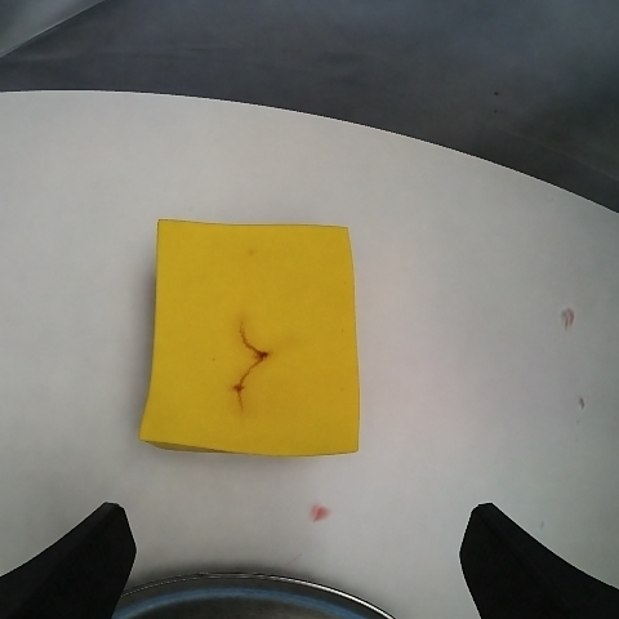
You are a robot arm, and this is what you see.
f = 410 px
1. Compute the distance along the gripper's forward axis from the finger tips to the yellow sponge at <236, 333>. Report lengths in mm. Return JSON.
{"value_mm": 98}
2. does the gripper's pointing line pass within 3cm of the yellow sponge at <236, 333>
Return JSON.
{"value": false}
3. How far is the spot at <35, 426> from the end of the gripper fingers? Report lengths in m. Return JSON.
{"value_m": 0.20}
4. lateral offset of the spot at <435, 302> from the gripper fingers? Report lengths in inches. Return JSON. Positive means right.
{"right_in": 4}
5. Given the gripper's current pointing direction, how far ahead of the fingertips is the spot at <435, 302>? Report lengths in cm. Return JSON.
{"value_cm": 19}
